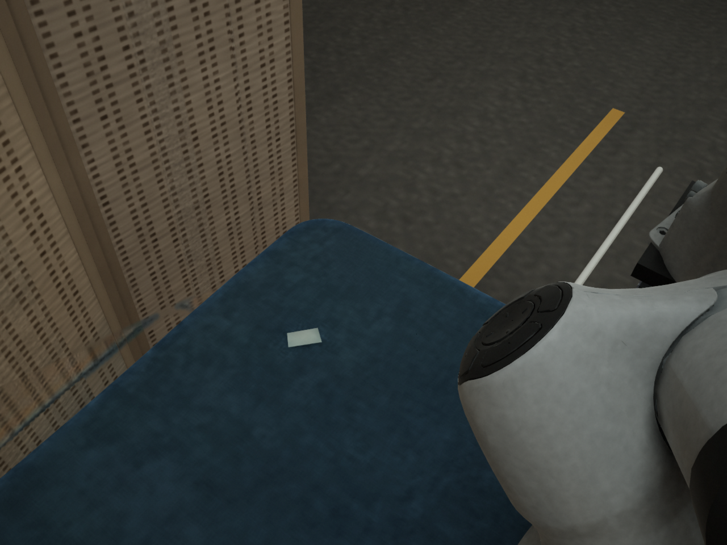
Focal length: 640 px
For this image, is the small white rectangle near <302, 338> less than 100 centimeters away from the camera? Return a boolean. true
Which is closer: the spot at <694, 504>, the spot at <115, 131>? Closer: the spot at <694, 504>
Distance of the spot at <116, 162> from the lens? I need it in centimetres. Roughly 100.6 centimeters from the viewpoint.
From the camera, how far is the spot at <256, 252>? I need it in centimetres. About 143.2 centimeters.
